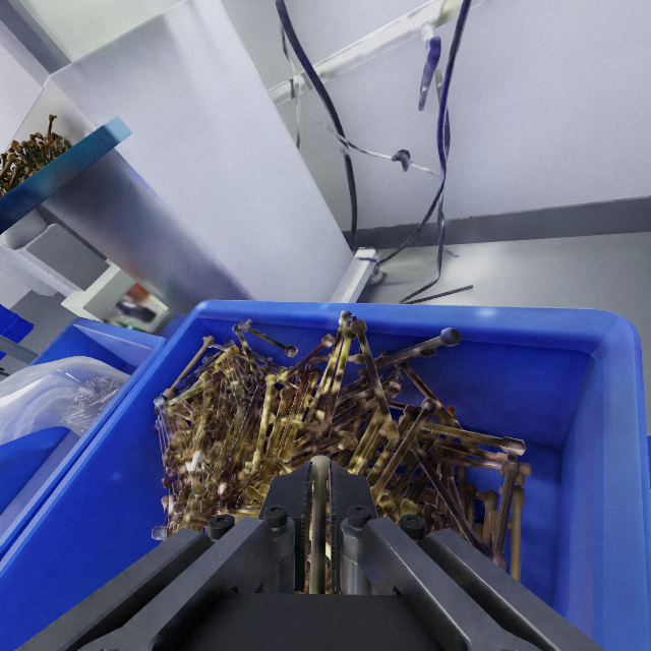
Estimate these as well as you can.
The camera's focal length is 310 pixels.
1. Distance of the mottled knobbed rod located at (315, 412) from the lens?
223 millimeters.
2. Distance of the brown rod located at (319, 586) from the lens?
107 millimeters.
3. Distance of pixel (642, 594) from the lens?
108 millimeters.
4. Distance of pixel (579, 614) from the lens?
132 millimeters.
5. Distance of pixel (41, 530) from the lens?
283 millimeters.
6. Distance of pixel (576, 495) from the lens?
171 millimeters.
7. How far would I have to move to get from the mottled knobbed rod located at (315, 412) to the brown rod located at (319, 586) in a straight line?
120 millimeters.
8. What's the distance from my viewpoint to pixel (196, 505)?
289 millimeters.
